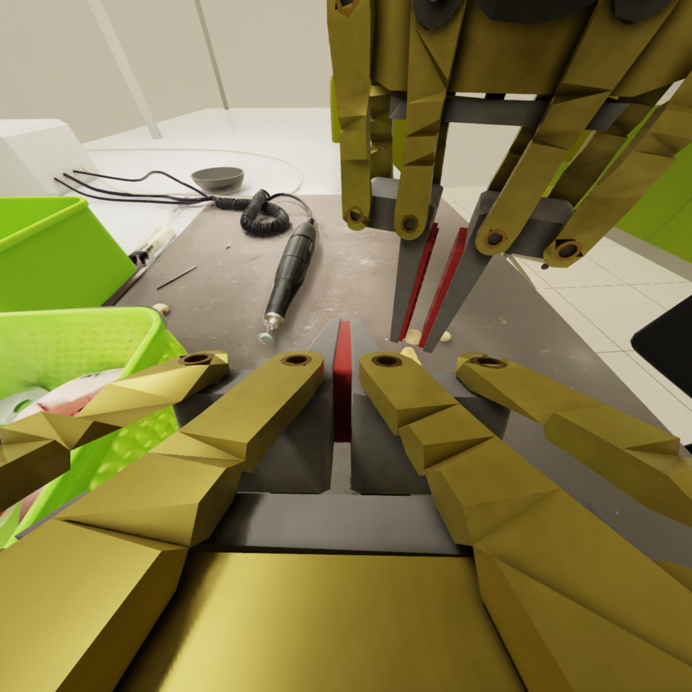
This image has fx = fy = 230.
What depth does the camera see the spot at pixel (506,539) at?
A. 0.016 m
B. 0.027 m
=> A
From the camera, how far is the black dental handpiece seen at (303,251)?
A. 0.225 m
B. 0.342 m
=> A
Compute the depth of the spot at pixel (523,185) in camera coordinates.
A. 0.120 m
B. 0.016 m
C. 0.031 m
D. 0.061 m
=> D
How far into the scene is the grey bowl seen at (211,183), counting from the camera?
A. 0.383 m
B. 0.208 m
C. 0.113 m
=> A
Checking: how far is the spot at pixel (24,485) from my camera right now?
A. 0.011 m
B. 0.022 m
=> B
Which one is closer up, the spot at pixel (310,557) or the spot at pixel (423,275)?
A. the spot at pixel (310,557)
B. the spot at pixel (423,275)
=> A
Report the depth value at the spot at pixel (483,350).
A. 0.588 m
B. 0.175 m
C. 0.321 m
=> B
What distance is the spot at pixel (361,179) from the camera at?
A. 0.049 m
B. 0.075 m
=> B
